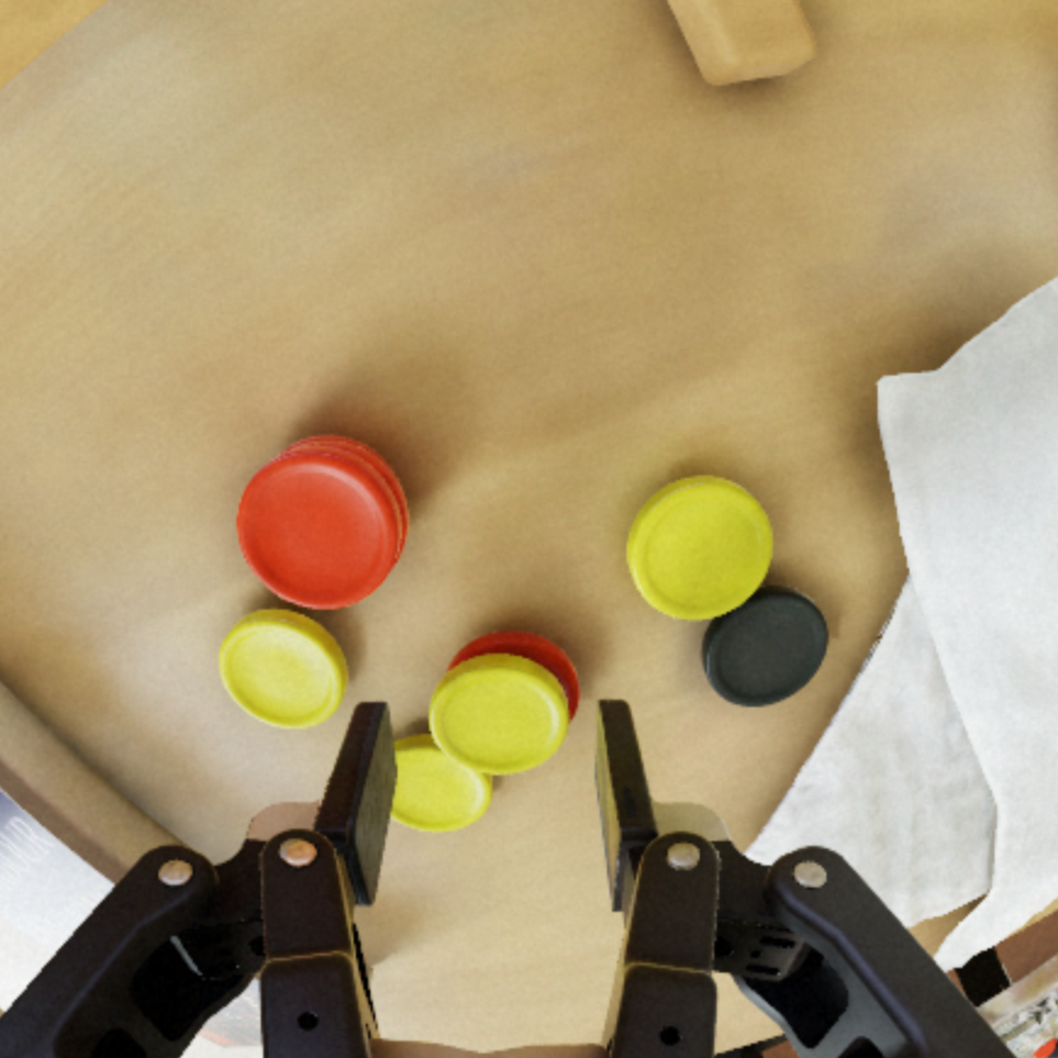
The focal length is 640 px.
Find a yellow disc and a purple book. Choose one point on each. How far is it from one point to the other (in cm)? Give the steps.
Yellow disc: pixel (466, 713), depth: about 14.2 cm
Purple book: pixel (35, 795), depth: about 14.5 cm
Offset across the image: about 13.1 cm
Depth offset = 14.5 - 14.2 = 0.3 cm
Total distance = sqrt(offset across the image^2 + depth offset^2) = sqrt(13.1^2 + 0.3^2) = 13.1 cm
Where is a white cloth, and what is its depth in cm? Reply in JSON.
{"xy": [1003, 761], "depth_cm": 14.1}
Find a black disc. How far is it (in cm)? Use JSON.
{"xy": [739, 659], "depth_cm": 14.3}
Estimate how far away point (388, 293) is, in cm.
11.0
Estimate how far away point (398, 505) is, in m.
0.118
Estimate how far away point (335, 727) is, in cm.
15.9
